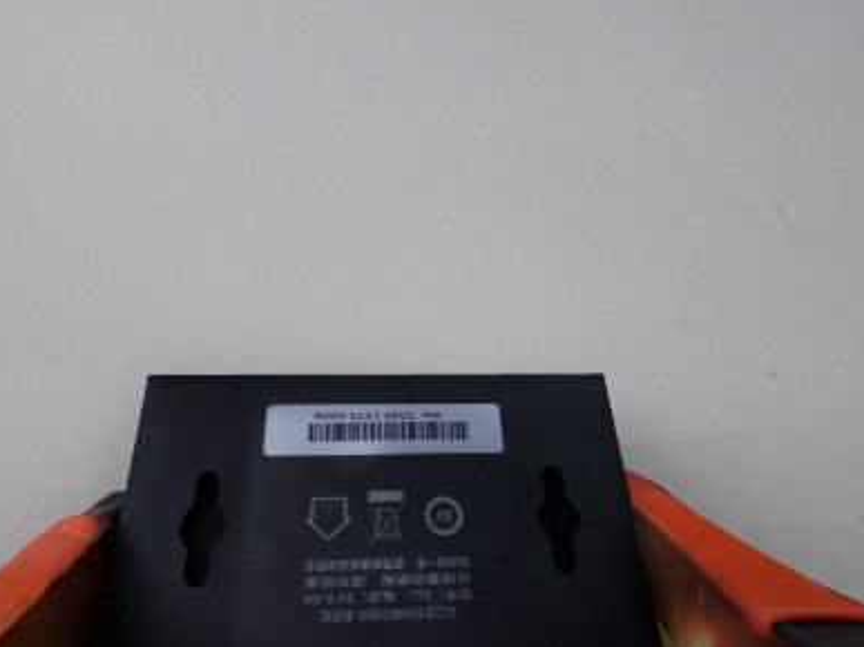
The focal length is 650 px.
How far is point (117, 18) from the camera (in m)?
0.21
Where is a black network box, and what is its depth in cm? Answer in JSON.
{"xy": [472, 549], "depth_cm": 10.3}
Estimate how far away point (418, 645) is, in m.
0.10
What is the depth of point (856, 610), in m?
0.08
